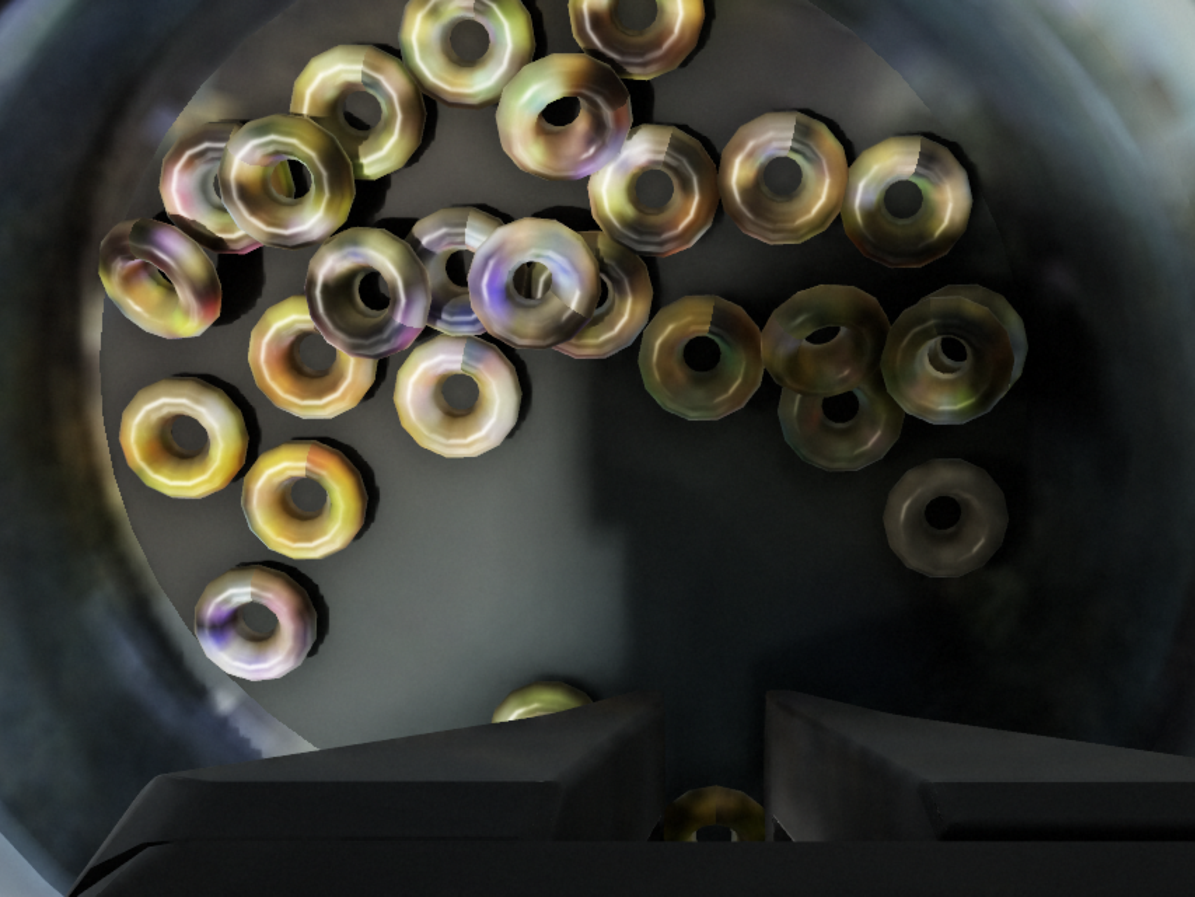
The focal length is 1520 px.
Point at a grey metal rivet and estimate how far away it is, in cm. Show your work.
Pixel: (986, 506)
Edge pixels: (882, 517), (1008, 517)
Size in pixels = 1008 − 882 = 126 px
True size ≈ 1.1 cm
Distance from the camera = focal length × true size ÷ size in pixels = 1520 × 1.1 ÷ 126 = 13.3 cm
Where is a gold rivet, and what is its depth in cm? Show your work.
Pixel: (159, 416)
Edge pixels: (140, 389), (226, 484)
Size in pixels = √((226 − 140)² + (484 − 389)²) = 128 px
True size ≈ 1.1 cm
Distance from the camera = focal length × true size ÷ size in pixels = 1520 × 1.1 ÷ 128 = 13.1 cm
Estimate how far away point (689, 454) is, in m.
0.14
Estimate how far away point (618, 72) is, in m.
0.13
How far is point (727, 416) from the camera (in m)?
0.14
